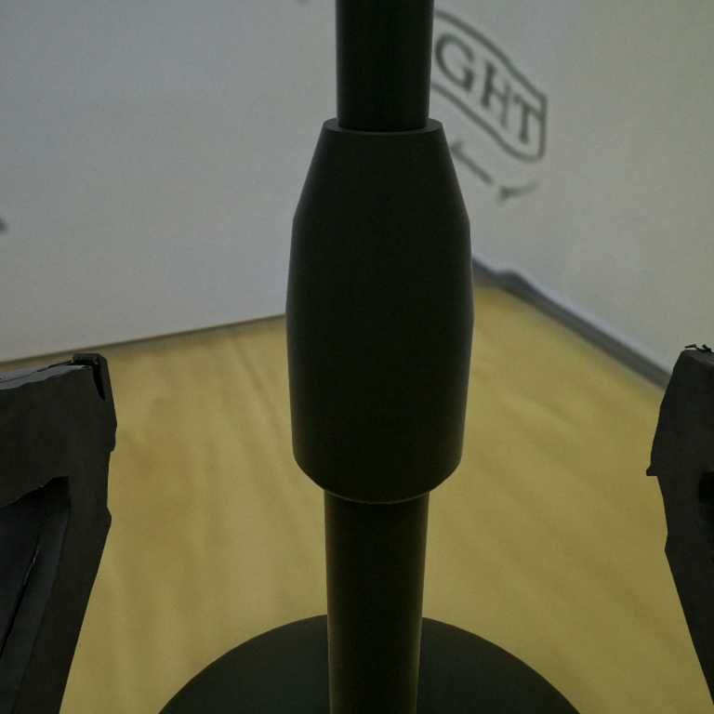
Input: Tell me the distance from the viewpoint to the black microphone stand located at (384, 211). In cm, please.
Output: 7.4 centimeters.
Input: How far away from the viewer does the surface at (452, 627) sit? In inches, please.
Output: 7.5 inches.
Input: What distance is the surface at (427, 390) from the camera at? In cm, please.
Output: 8.3 centimeters.
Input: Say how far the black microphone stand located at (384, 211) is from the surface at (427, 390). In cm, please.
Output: 2.2 centimeters.
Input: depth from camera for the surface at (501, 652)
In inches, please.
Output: 7.2 inches.
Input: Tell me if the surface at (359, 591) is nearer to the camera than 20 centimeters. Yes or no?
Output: Yes.
